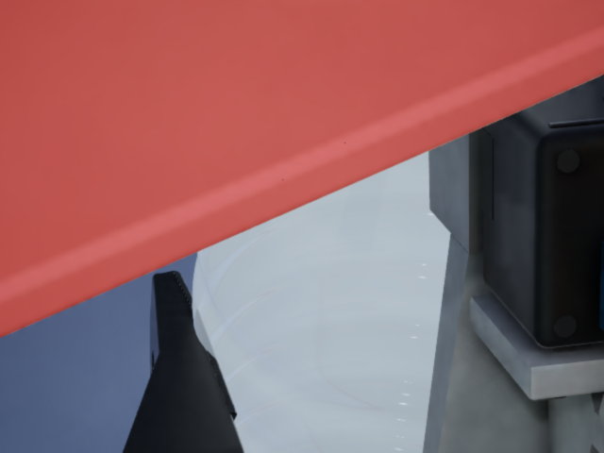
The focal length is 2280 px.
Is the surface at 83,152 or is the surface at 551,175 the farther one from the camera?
the surface at 551,175
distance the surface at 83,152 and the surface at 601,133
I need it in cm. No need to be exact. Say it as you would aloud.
ten centimetres
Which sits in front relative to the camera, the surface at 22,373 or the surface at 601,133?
the surface at 601,133
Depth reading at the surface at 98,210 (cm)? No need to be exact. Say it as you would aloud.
twenty centimetres
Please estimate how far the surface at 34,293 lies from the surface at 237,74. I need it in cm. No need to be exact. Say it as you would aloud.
three centimetres
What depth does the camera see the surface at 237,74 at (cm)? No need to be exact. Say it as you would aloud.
twenty-one centimetres
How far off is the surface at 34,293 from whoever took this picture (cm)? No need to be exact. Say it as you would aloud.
twenty centimetres
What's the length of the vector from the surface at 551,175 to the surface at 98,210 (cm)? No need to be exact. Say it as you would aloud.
nine centimetres
